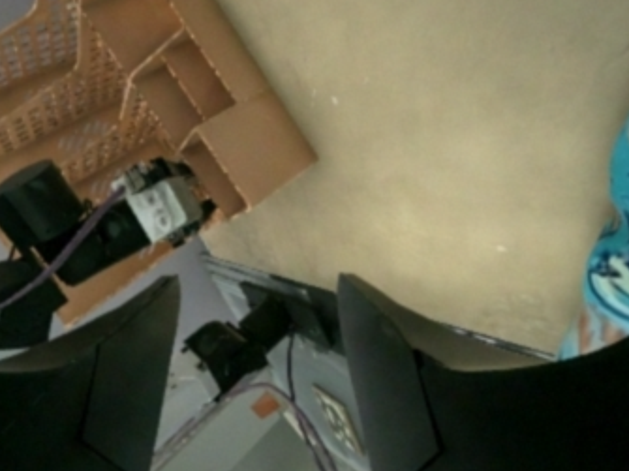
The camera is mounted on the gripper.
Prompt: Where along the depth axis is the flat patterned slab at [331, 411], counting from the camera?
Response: 77.9 cm

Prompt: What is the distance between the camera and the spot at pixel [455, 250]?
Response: 35.0 cm

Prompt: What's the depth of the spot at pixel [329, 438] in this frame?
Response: 94.1 cm

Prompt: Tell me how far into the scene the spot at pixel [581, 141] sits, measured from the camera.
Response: 24.3 cm

